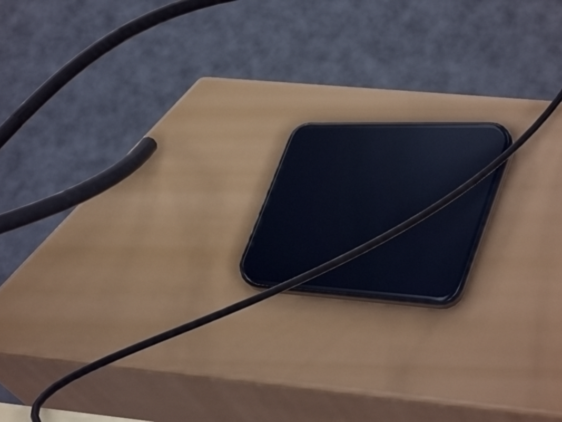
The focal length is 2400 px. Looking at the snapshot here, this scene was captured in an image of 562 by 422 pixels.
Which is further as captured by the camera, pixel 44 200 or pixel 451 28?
pixel 451 28

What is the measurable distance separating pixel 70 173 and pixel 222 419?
26.88 inches

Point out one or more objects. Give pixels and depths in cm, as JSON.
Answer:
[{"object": "thin black cable", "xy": [116, 354], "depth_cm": 72.4}]

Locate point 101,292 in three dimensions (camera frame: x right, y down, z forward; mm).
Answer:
(-64, 29, 853)

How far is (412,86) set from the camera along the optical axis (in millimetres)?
1525

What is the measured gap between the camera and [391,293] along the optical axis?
819 mm

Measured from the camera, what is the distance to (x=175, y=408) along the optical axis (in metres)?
0.89

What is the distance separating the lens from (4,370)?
2.883 ft

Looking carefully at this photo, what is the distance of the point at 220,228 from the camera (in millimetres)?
851

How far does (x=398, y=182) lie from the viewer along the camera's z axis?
0.83m

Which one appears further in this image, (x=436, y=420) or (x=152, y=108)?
(x=152, y=108)

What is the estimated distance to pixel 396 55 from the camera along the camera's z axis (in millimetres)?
1535

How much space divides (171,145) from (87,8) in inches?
29.28

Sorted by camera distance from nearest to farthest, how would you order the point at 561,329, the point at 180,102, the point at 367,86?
the point at 561,329, the point at 180,102, the point at 367,86

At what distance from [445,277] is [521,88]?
705 millimetres

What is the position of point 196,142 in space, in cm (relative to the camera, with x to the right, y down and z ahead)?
(-3.1, -2.5, 86.5)

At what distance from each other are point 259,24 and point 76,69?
790 mm

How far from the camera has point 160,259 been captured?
85.2 centimetres
